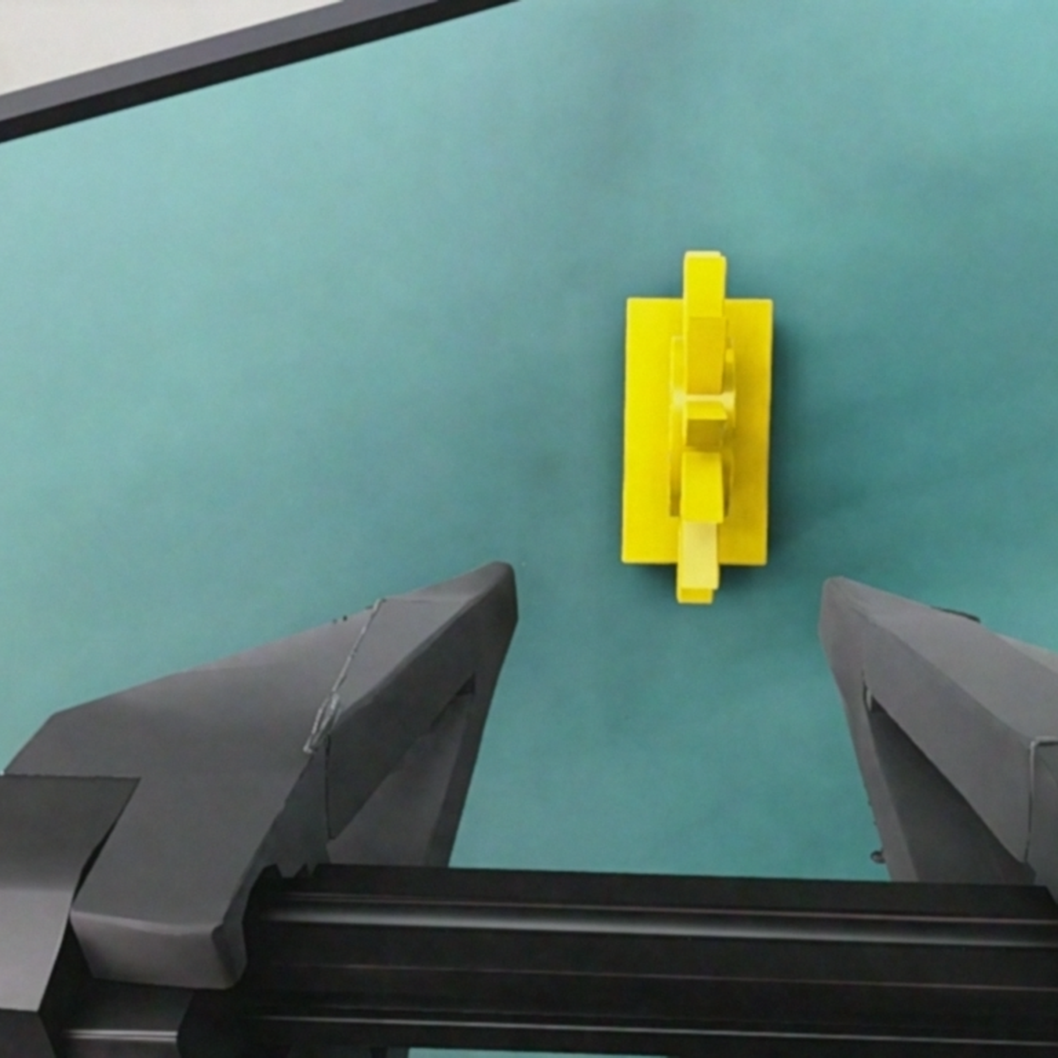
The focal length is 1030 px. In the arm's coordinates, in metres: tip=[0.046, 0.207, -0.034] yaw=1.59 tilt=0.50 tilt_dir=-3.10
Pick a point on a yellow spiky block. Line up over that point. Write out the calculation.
Yellow spiky block: pixel (688, 477)
Where the gripper would land: (667, 561)
Gap right in the image ≈ 0.002 m
Gap up in the image ≈ 0.015 m
Image right, in the arm's axes = (cos(yaw), sin(yaw)) = (cos(1.59), sin(1.59)) = (-0.019, 1.000)
Image up, in the arm's axes = (-sin(yaw), cos(yaw)) = (-1.000, -0.019)
Move = gap right × image right + gap up × image up = 0.002 × (-0.019, 1.000) + 0.015 × (-1.000, -0.019) = (-0.015, 0.002) m
New position = tip + move = (0.046, 0.207) + (-0.015, 0.002) = (0.031, 0.209) m
Distance to move = √((-0.015)² + 0.002²) = 0.015 m
Lined up before the move (within 0.02 m)? 0.015 < 0.02, so yes
